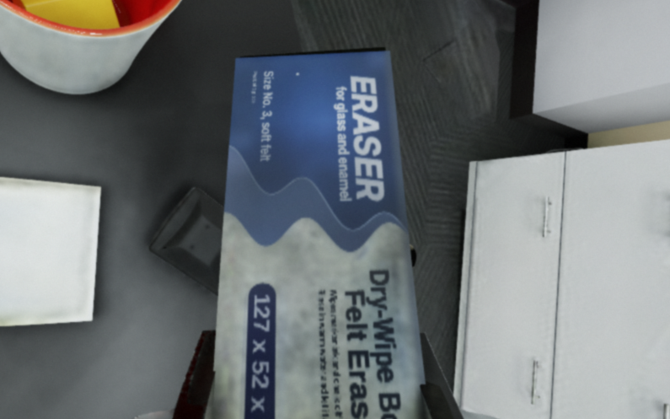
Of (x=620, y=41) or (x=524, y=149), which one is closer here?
(x=620, y=41)

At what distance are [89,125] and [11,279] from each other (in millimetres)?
96

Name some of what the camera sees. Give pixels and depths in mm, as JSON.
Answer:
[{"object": "eraser box", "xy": [340, 245], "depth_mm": 115}]

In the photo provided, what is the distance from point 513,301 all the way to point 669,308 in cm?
42.1

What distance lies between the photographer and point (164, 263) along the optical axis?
0.862 feet

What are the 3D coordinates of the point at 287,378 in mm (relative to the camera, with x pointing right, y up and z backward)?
(-12, -41, -102)

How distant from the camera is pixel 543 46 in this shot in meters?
1.753

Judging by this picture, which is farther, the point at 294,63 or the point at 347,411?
the point at 294,63

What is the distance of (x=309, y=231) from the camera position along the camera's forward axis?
11.7 cm

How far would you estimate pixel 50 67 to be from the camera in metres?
0.189

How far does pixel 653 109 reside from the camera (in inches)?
64.18

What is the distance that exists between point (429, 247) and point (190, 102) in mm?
1389

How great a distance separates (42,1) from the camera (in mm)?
189

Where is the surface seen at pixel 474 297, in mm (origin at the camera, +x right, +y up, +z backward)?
(507, -323, -1606)

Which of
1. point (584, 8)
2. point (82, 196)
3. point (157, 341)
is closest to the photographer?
point (82, 196)

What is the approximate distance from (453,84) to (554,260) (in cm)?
73.0

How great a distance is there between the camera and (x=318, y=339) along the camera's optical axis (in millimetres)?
105

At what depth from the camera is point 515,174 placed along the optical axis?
1531 mm
